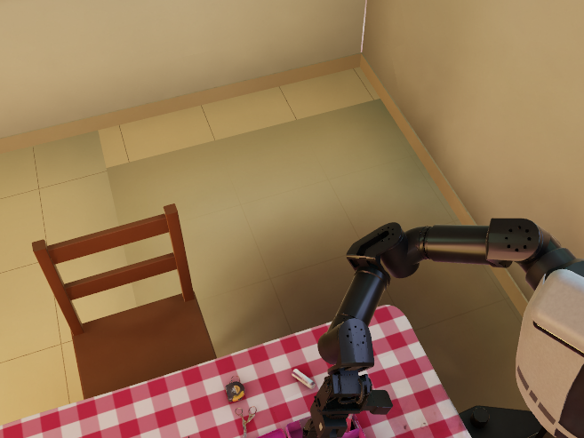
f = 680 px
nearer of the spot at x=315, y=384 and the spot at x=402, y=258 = spot at x=402, y=258
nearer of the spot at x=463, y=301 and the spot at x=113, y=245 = spot at x=113, y=245
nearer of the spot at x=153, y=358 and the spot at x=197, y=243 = spot at x=153, y=358
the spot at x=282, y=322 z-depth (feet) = 9.1
